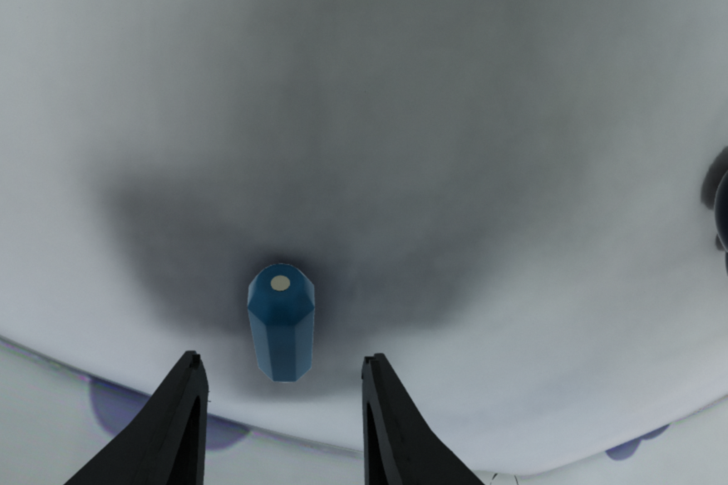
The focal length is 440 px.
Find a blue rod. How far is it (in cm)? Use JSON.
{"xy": [292, 330], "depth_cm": 11.8}
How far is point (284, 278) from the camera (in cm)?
11.7
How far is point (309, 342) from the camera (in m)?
0.132
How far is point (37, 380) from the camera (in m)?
0.174
